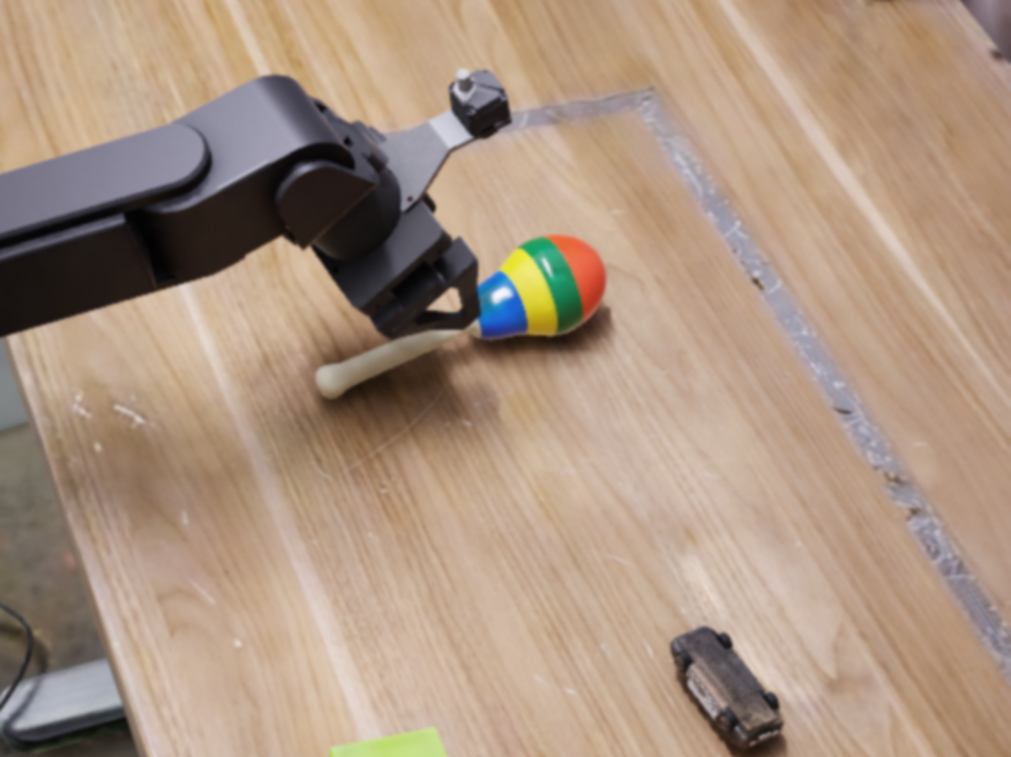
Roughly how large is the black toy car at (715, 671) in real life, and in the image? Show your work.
True span ≈ 7.2 cm
Edges: (686, 633), (767, 738)
Span in pixels = √((767 − 686)² + (738 − 633)²) = 133 px
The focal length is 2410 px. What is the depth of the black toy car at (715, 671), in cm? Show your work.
Distance = focal length × true span ÷ span in pixels = 2410 × 7.2 ÷ 133 = 130.5 cm
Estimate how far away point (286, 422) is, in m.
1.398
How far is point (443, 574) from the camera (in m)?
1.331
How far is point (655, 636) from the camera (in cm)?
131.5
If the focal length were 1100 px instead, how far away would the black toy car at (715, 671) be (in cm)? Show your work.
Distance = focal length × true span ÷ span in pixels = 1100 × 7.2 ÷ 133 = 59.5 cm
